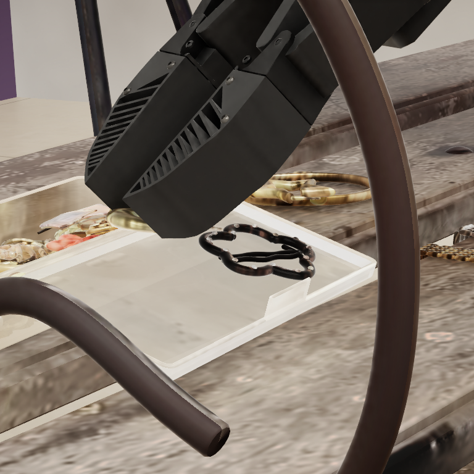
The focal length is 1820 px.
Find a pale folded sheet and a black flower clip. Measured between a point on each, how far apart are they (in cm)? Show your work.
Pale folded sheet: at (79, 216), depth ≈ 72.5 cm
Black flower clip: at (309, 269), depth ≈ 68.8 cm
Difference across the image ≈ 9.3 cm
Depth difference = 72.5 − 68.8 = 3.7 cm
Distance = √(difference across the image² + depth difference²) = √(9.3² + 3.7²) = 10.0 cm
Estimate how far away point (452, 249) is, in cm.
74.9
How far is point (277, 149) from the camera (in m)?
0.634
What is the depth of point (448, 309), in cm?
67.2
